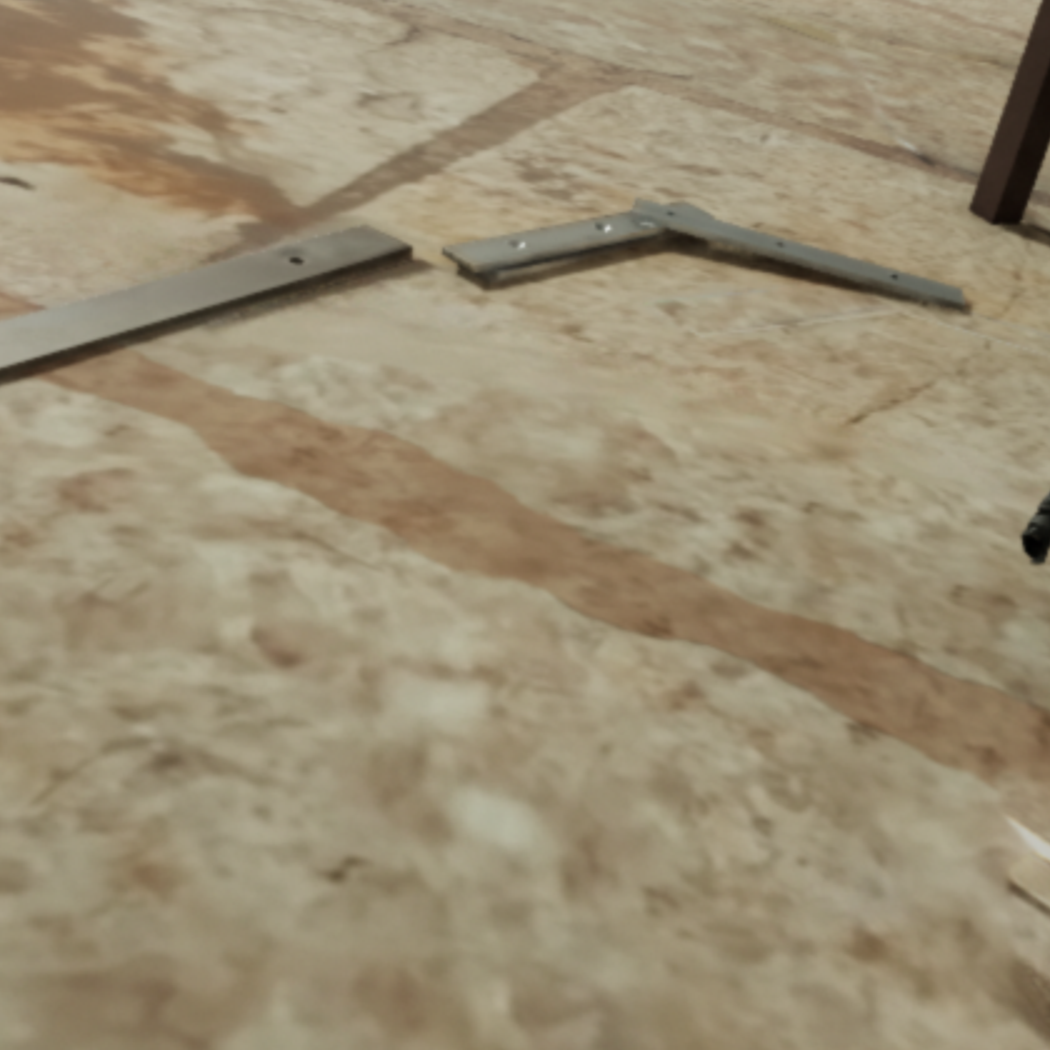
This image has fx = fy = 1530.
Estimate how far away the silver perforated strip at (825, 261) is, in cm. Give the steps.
Real span ≈ 18.3 cm
Edge pixels: (632, 207), (964, 300)
Apparent span = √((964 − 632)² + (300 − 207)²) = 345 px
Depth = focal length × real span ÷ apparent span = 1530 × 18.3 ÷ 345 = 81.2 cm
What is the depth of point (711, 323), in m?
0.73
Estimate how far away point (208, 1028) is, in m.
0.34
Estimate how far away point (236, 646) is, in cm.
45.9
